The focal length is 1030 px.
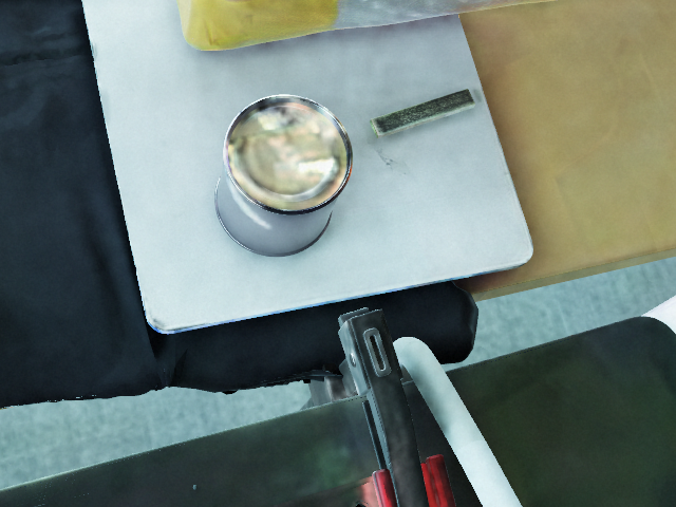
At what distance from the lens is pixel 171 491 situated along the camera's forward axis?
1.464 feet

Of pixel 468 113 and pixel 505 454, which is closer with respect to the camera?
pixel 505 454

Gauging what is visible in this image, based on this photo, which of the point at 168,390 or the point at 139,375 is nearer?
the point at 139,375

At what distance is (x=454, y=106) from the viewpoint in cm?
54.2

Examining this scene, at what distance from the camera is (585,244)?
0.555m

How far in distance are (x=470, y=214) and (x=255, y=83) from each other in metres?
0.130

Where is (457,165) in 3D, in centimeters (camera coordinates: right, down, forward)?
(6.2, -4.6, 53.5)

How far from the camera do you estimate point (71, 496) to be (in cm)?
43.9

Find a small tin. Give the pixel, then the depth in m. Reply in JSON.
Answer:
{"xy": [295, 147], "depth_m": 0.466}

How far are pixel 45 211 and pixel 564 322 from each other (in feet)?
2.978

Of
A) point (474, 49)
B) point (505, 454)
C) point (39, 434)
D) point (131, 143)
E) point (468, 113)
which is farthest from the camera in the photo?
point (39, 434)

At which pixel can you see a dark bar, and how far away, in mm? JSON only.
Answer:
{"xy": [432, 110], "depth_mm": 539}

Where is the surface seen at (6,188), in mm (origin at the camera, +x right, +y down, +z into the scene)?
(-162, -32, 500)

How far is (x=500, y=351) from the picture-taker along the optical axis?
49.97 inches

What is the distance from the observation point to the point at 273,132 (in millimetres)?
466

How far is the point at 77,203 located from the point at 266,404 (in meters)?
0.726

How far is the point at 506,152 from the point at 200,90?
0.171 meters

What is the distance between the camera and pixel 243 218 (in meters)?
0.472

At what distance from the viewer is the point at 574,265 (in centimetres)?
55.0
